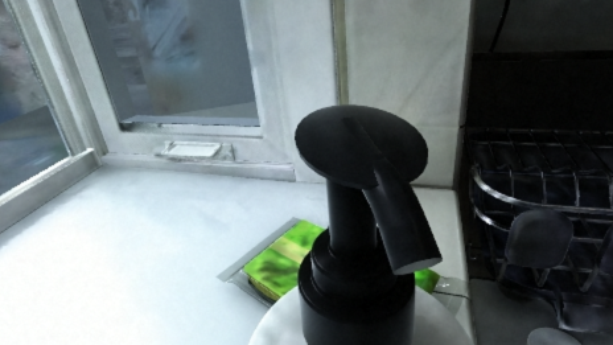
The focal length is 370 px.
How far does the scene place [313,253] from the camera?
3.22 inches

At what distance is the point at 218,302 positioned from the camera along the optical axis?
0.270 meters

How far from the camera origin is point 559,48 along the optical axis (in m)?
0.607

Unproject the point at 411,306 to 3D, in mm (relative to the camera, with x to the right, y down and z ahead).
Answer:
(22, 28, 81)

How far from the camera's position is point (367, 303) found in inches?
3.04

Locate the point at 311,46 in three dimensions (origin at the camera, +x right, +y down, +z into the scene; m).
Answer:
(0.004, -0.111, 0.319)

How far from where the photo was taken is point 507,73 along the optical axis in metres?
0.505

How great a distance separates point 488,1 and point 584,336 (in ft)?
1.681

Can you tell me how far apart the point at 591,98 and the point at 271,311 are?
0.569 meters

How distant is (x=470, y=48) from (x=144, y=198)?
34.4 cm

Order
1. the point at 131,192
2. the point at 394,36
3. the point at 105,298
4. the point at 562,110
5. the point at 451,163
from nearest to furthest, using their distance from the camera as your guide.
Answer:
the point at 105,298
the point at 394,36
the point at 451,163
the point at 131,192
the point at 562,110

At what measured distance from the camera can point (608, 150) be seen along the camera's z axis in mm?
545

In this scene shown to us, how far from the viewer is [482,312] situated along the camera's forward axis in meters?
0.348

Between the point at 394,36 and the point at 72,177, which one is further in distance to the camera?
the point at 72,177

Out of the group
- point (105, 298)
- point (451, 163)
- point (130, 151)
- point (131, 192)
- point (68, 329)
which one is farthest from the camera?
point (130, 151)

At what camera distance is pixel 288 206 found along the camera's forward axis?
361 mm

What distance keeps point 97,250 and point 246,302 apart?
0.504 ft

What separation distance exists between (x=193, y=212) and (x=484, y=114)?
0.433 metres

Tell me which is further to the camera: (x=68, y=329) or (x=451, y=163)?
(x=451, y=163)

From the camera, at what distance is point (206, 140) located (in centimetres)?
42.0

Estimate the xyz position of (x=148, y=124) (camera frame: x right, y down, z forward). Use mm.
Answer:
(-185, -57, 432)

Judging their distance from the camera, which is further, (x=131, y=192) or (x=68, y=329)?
(x=131, y=192)

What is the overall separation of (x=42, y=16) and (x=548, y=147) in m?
0.687
